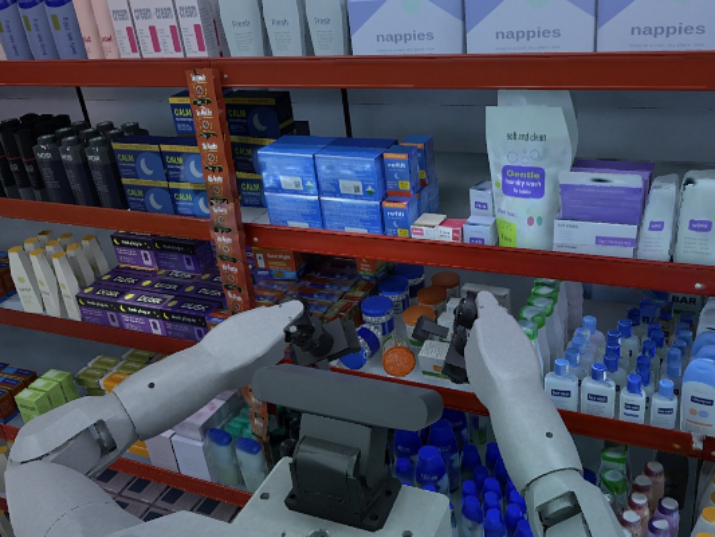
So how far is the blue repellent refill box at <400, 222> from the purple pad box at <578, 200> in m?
0.3
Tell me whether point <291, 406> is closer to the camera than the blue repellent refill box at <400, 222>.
Yes
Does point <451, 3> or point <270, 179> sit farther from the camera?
point <270, 179>
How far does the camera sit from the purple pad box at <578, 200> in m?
1.2
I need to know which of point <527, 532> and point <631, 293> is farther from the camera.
point <631, 293>
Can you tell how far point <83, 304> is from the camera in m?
1.8
